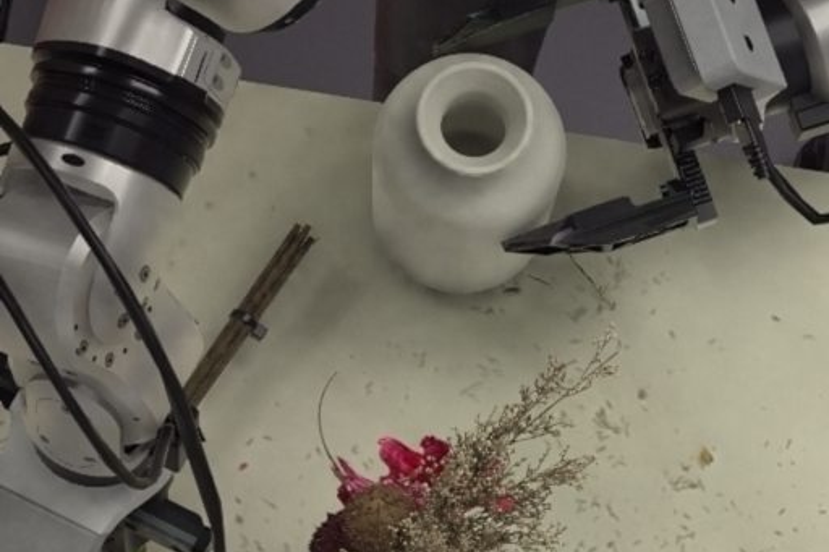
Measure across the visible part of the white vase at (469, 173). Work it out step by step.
Actual size ≈ 7.6 cm
Endpoints: (372, 173), (563, 173)
Apparent size = 563 - 372 = 191 px
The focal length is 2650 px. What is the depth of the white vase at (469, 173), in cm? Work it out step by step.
Distance = focal length × actual size / apparent size = 2650 × 7.6 / 191 = 105.4 cm
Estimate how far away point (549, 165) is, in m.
1.043
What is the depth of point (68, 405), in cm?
83.4
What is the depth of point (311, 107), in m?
1.152
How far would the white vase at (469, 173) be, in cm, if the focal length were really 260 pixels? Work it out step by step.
Distance = focal length × actual size / apparent size = 260 × 7.6 / 191 = 10.3 cm
